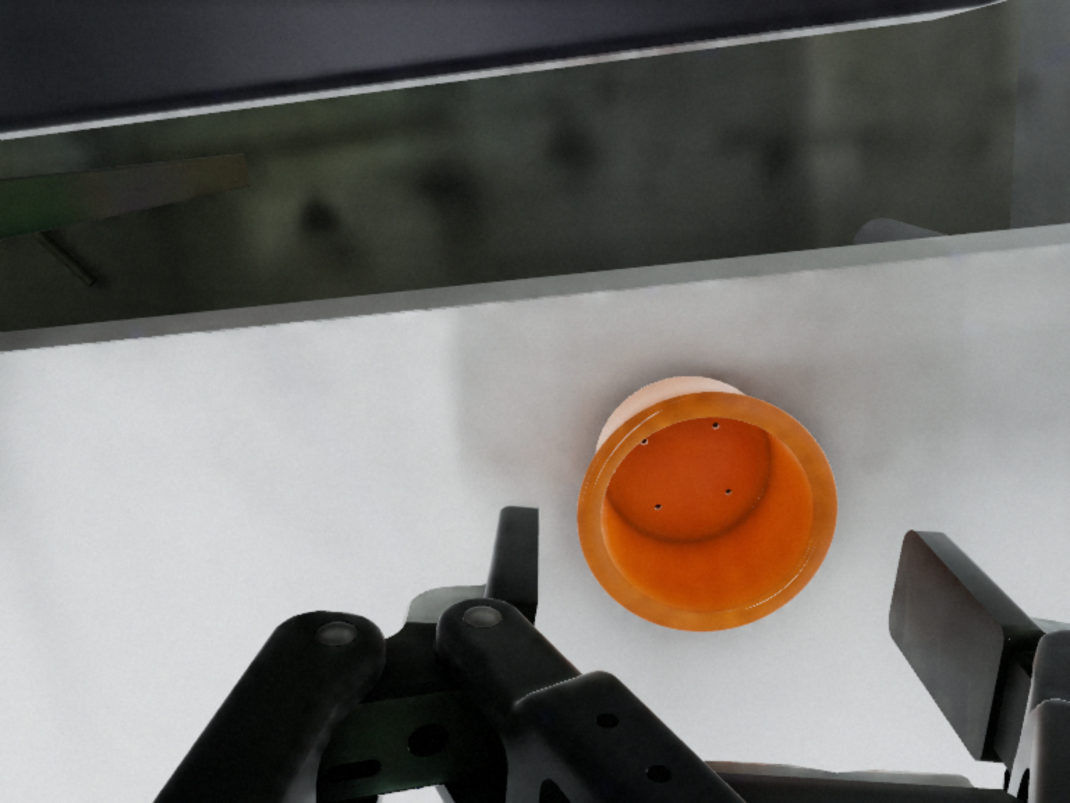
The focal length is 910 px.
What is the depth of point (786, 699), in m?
0.23
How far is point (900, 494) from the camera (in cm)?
21.3
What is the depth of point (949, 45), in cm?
75.3
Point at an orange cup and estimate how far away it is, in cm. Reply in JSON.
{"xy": [681, 569], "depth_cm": 20.2}
